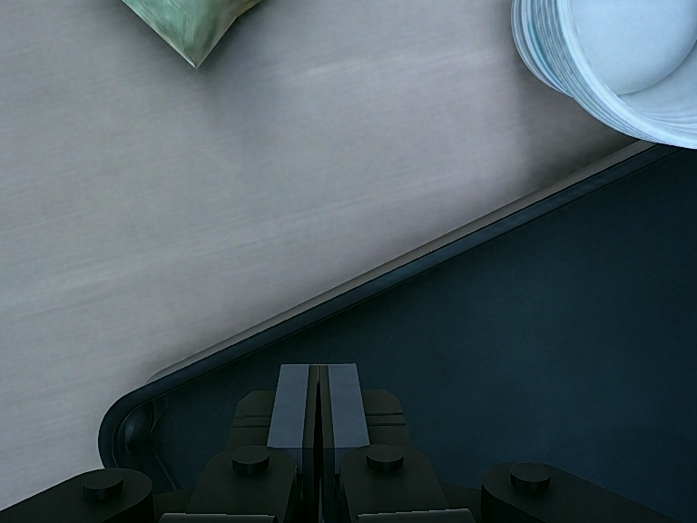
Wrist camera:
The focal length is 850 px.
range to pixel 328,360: 29.6 cm
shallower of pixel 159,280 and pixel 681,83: pixel 681,83
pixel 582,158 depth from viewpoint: 28.8 cm
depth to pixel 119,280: 29.4 cm
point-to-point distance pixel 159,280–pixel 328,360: 6.5 cm
